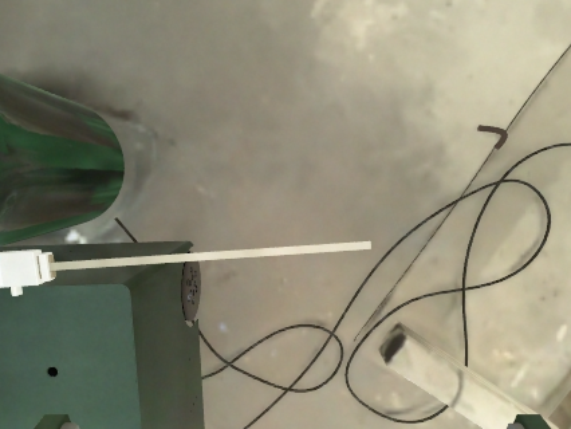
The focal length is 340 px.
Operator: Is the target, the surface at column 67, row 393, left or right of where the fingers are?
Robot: left
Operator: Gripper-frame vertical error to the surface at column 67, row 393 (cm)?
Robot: 27 cm down
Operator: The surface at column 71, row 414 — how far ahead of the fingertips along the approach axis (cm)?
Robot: 20 cm
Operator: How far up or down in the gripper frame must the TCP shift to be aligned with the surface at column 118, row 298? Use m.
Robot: 0.16 m down
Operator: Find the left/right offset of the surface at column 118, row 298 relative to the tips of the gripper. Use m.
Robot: 0.19 m left
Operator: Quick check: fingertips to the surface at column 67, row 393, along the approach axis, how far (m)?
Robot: 0.21 m
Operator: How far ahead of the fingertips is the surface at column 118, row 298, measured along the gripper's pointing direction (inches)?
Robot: 10 in
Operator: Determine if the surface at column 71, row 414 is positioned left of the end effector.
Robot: yep
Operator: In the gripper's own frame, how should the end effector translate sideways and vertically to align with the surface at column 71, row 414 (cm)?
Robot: 25 cm left and 29 cm down
